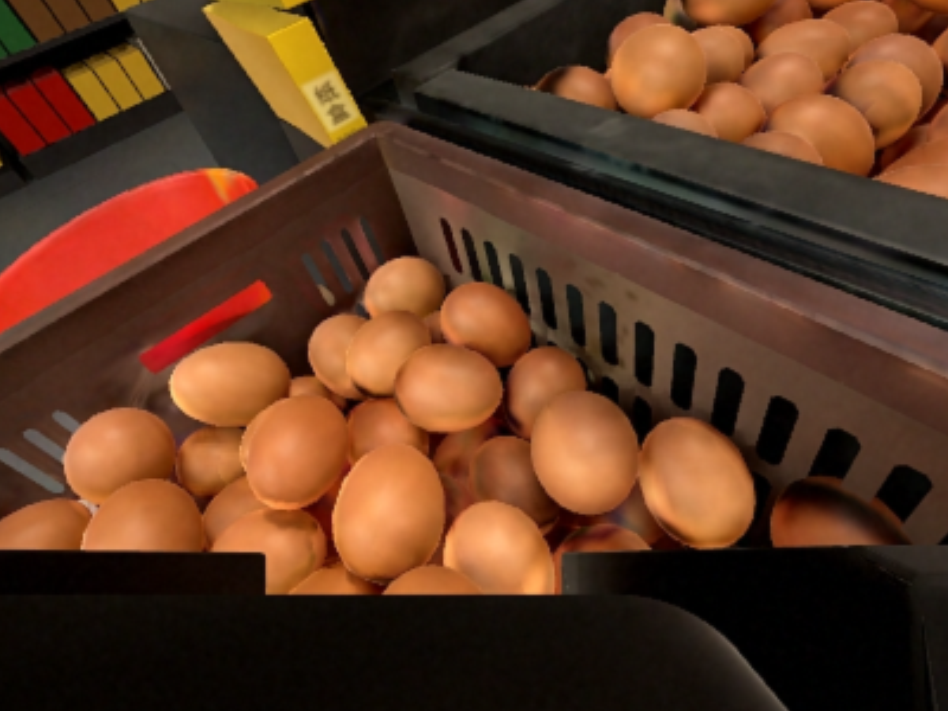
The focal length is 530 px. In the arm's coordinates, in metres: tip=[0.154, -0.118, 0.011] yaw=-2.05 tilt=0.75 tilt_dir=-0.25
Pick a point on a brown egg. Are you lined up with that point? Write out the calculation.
Brown egg: at (572, 432)
Going straight down, the gripper lands at: (491, 678)
Offset right in the picture ≈ 0.031 m
Offset up in the picture ≈ 0.077 m
Picture right, in the arm's axes = (cos(yaw), sin(yaw)) = (cos(-2.05), sin(-2.05)) = (-0.461, -0.887)
Picture up, in the arm's axes = (-sin(yaw), cos(yaw)) = (0.887, -0.461)
Move = offset right × picture right + offset up × picture up = 0.031 × (-0.461, -0.887) + 0.077 × (0.887, -0.461) = (0.054, -0.063) m
New position = tip + move = (0.154, -0.118) + (0.054, -0.063) = (0.208, -0.181) m
Distance to move = √(0.054² + (-0.063)²) = 0.083 m
Lined up (within 0.02 m)? 0.083 ≥ 0.02, so no
